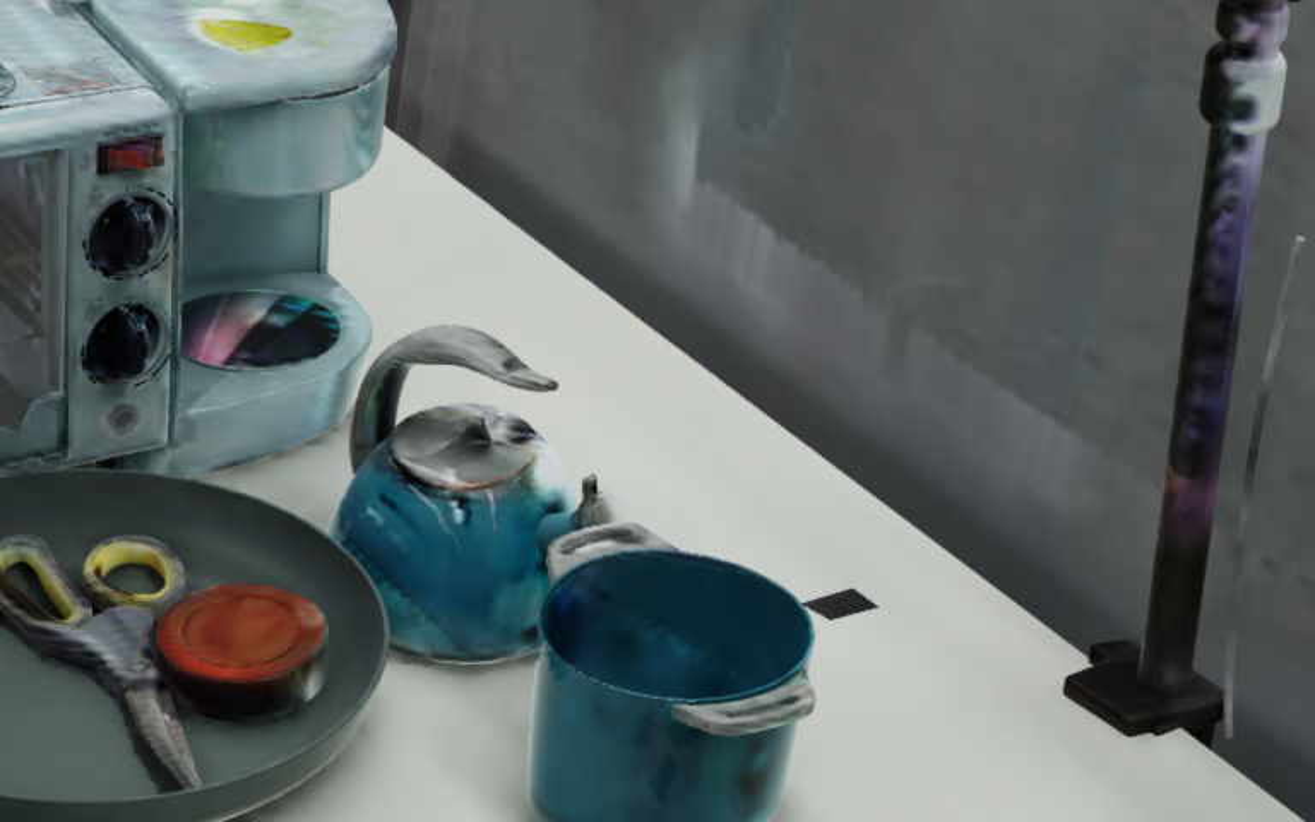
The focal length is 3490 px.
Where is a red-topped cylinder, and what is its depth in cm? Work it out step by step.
Pixel: (245, 680)
Edge pixels: (156, 653), (328, 653)
Size in pixels = 328 - 156 = 172 px
True size ≈ 7.2 cm
Distance = focal length · true size / size in pixels = 3490 · 7.2 / 172 = 146.1 cm
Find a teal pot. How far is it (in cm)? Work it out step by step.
Pixel: (630, 658)
Edge pixels: (534, 672), (807, 672)
Size in pixels = 807 - 534 = 273 px
True size ≈ 11.0 cm
Distance = focal length · true size / size in pixels = 3490 · 11.0 / 273 = 140.6 cm
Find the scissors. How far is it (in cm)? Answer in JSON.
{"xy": [72, 637], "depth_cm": 148.3}
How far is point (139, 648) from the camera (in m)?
1.481
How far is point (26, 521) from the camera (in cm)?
155.7
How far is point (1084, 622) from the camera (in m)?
2.011
